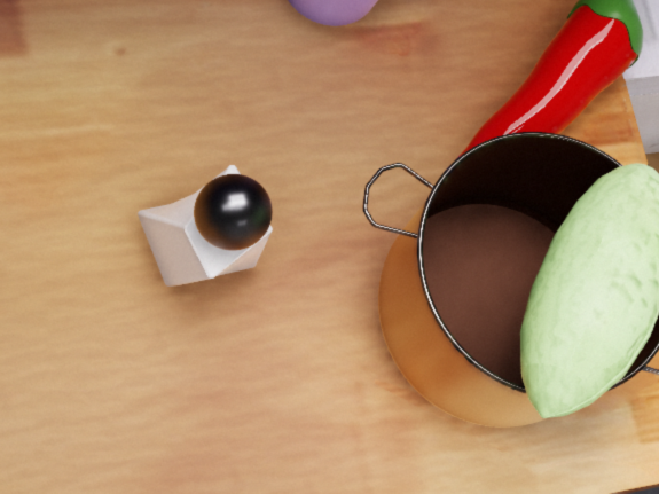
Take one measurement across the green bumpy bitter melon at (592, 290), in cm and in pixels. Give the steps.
True size ≈ 4.3 cm
Edges: (540, 268), (657, 318)
Size in the image = √((657 − 540)² + (318 − 268)²) = 127 px
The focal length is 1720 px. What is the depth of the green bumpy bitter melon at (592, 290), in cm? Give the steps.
Distance from the camera = focal length × true size / size in the image = 1720 × 4.3 / 127 = 58.2 cm
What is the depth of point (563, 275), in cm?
57.8
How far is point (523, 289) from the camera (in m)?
0.675
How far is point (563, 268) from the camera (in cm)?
58.0
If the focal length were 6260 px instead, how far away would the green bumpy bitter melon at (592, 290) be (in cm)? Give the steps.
Distance from the camera = focal length × true size / size in the image = 6260 × 4.3 / 127 = 212.0 cm
